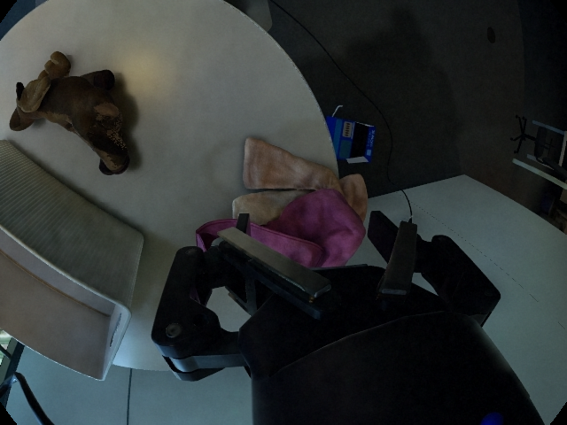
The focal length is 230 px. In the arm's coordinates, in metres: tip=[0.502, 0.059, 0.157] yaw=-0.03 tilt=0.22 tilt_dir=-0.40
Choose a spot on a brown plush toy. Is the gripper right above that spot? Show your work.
Brown plush toy: pixel (58, 97)
Going straight down, the gripper lands at: (262, 156)
Error right in the image ~ -0.257 m
Error up in the image ~ 0.124 m
Image right, in the arm's axes = (cos(yaw), sin(yaw)) = (cos(-0.03), sin(-0.03)) = (1.000, -0.030)
Image up, in the arm's axes = (-sin(yaw), cos(yaw)) = (0.030, 1.000)
Move = error right * image right + error up * image up = -0.257 * (1.000, -0.030) + 0.124 * (0.030, 1.000) = (-0.253, 0.132) m
Goal = tip + move = (0.502, 0.059) + (-0.253, 0.132) = (0.249, 0.191) m
Distance to move = sqrt((-0.253)**2 + 0.132**2) = 0.285 m
Lined up (within 0.02 m)? 0.285 >= 0.02, so no
